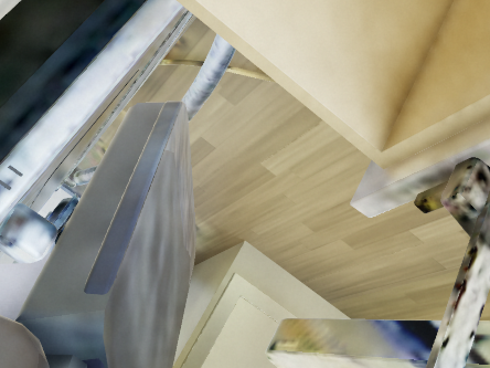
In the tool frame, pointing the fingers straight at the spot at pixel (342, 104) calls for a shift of 1.7 centimeters to the right and 12.5 centimeters down.
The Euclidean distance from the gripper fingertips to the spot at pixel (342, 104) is 32.5 centimeters.
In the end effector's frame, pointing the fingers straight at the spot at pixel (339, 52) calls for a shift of 1.6 centimeters to the right and 10.2 centimeters down.
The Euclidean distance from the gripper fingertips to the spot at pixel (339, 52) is 34.2 centimeters.
